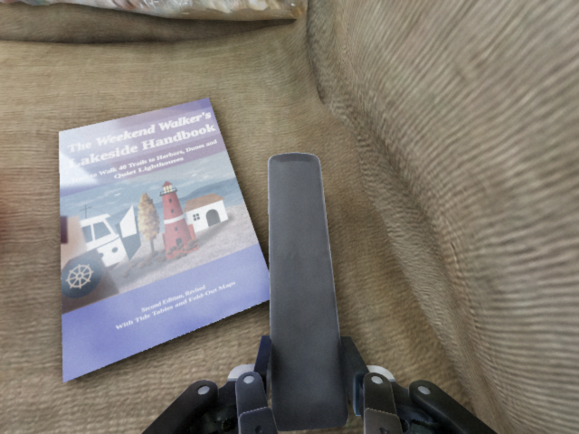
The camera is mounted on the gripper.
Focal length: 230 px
Depth of the spot at (264, 367) from the viewer (inches)? Round it. -> 5 in.
Depth of the spot at (118, 121) from the viewer (inches)? Round it. -> 9 in.
Depth of the purple book @ (167, 175) from the viewer (inches)? Round it. -> 8 in.
Depth of the spot at (131, 375) from the viewer (inches)? Round it. -> 6 in.
